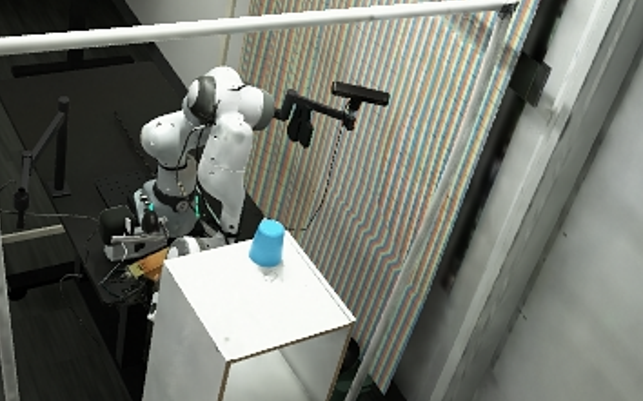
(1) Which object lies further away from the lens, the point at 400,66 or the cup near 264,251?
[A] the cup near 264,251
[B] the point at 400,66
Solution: [B] the point at 400,66
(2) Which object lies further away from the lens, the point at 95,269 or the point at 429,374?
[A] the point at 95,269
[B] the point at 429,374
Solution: [B] the point at 429,374
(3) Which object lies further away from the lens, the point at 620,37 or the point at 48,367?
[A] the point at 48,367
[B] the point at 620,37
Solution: [A] the point at 48,367
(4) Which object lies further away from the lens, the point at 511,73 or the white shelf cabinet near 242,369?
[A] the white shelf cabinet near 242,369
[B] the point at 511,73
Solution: [B] the point at 511,73
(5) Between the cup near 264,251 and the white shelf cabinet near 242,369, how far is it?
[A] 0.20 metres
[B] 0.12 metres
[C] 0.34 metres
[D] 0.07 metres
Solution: [C] 0.34 metres
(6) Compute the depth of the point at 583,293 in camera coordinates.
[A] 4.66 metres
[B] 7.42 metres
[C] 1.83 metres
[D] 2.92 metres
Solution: [D] 2.92 metres
